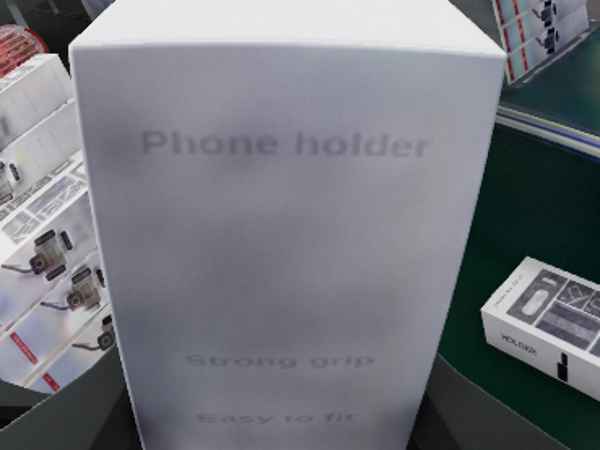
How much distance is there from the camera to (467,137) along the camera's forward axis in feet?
0.185

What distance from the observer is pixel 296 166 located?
0.188ft

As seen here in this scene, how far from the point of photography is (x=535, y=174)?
0.581m

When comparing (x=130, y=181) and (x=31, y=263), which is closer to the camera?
(x=130, y=181)

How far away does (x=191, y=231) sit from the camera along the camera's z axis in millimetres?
61

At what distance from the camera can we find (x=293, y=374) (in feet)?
0.245

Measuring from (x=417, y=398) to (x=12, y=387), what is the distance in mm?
196

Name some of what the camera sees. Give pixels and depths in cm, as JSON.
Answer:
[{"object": "white box", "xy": [285, 320], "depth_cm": 6.9}]

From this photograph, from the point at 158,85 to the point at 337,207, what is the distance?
0.022 m

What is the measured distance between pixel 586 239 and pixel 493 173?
0.147m

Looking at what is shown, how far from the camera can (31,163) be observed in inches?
18.11

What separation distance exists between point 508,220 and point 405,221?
51.9 cm

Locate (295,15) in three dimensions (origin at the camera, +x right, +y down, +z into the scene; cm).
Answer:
(0.0, -2.1, 5.8)

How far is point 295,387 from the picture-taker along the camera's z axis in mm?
76

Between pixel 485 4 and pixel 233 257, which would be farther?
pixel 485 4

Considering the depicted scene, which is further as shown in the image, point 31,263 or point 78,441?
point 31,263

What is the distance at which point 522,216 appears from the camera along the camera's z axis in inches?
21.32

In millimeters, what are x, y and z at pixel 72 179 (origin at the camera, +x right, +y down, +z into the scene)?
(-179, -36, 441)
